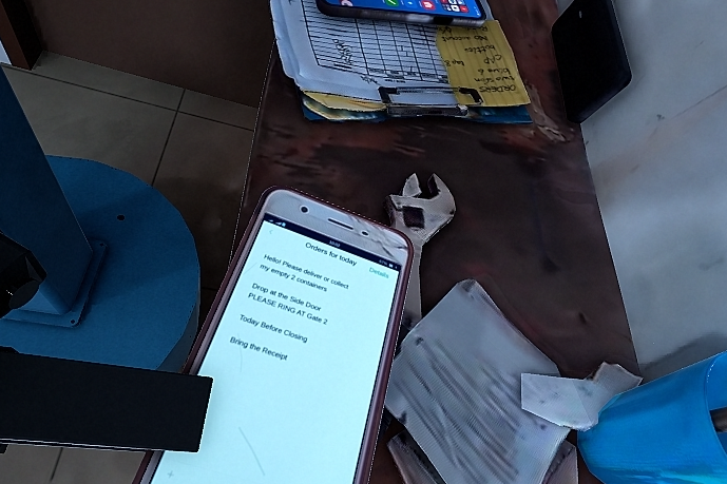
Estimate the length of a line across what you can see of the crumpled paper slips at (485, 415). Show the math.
True span ≈ 11.1 cm
Opposite edges: (409, 333), (544, 477)
Span in pixels = sqrt((544 - 409)^2 + (477 - 333)^2) = 197 px
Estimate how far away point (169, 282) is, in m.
0.91
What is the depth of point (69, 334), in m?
0.81
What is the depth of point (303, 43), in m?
0.35
